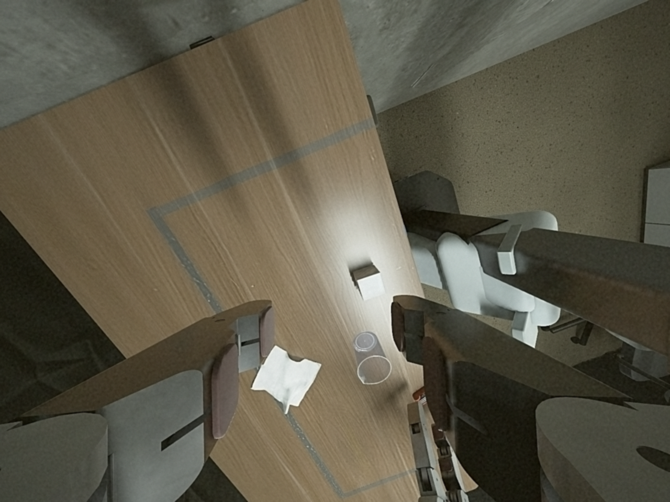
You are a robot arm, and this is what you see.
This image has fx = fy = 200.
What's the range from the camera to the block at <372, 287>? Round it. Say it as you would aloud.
Forty-four centimetres.

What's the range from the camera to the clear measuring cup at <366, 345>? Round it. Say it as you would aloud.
Forty-seven centimetres.

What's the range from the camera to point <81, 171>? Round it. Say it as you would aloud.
Thirty-eight centimetres.

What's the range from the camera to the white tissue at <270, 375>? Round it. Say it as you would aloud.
Fifty-three centimetres.

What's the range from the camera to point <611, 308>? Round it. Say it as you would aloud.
Thirty-four centimetres.

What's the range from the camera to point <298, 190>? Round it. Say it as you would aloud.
Forty-two centimetres.

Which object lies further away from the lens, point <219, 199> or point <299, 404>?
Point <299, 404>.

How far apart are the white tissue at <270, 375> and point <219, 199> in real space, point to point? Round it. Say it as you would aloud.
Forty-five centimetres.

